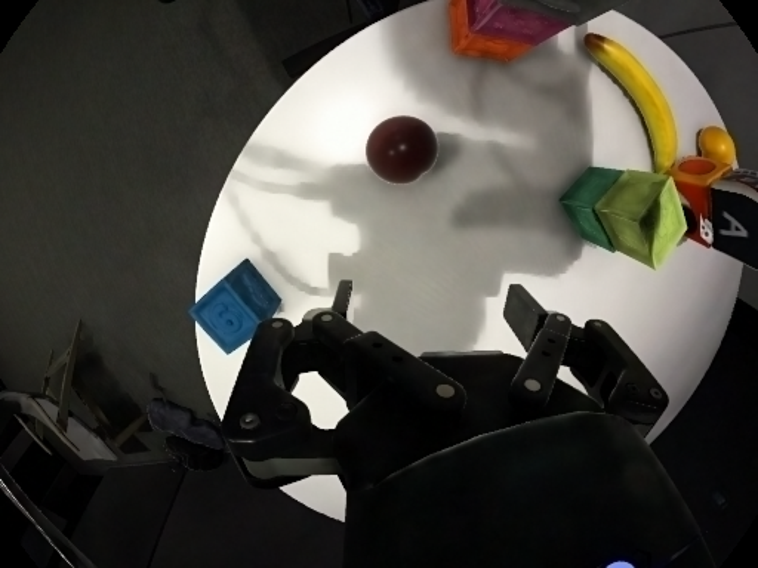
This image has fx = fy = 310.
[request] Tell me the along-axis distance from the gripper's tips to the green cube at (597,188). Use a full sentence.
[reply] Counting only the direction the gripper points, the green cube at (597,188) is ahead of the jaw tips by 7 centimeters.
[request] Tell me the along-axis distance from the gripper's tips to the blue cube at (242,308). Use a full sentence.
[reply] Counting only the direction the gripper points, the blue cube at (242,308) is ahead of the jaw tips by 5 centimeters.
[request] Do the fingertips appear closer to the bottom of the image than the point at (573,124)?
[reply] Yes.
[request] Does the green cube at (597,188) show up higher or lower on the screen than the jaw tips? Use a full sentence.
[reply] The green cube at (597,188) is higher in the photo.
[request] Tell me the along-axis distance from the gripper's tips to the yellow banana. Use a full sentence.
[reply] Counting only the direction the gripper points, the yellow banana is ahead of the jaw tips by 9 centimeters.
